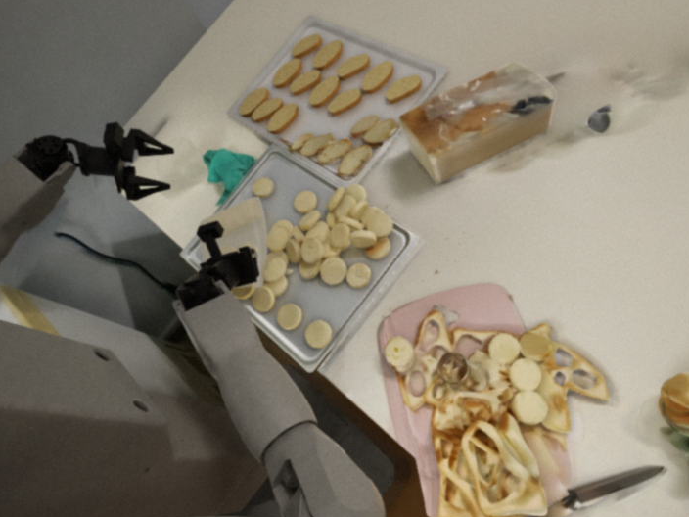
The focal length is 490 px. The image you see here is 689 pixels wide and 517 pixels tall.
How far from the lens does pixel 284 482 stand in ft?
2.254

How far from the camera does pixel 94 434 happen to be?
0.627 m

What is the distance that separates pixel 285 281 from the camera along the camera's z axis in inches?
40.99

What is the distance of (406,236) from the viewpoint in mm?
981

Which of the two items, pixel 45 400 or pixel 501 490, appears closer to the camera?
pixel 45 400

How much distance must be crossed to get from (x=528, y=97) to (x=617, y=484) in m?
0.640

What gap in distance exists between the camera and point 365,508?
0.592 m

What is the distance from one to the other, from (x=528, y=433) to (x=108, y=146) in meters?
0.898

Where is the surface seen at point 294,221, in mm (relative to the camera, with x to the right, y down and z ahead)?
(-112, -82, 1104)

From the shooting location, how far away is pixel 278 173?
1.172 metres

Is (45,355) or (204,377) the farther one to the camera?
(204,377)

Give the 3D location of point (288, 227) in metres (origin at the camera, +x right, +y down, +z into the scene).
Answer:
(-0.123, -0.068, 1.087)

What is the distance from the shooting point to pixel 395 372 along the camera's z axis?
34.34 inches

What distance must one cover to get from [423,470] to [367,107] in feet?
2.571

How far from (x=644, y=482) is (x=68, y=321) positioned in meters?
1.450

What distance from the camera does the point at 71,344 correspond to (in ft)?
2.407

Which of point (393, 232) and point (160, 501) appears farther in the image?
point (393, 232)
